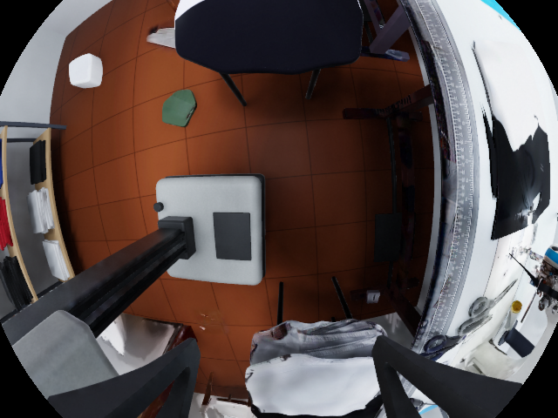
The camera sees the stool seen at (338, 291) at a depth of 0.895 m.
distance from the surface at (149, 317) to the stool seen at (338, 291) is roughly 1.320 m
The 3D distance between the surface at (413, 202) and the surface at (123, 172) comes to 1.524 m.
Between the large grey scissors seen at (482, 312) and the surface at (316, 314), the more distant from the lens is the surface at (316, 314).
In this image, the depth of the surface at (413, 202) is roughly 0.776 m.
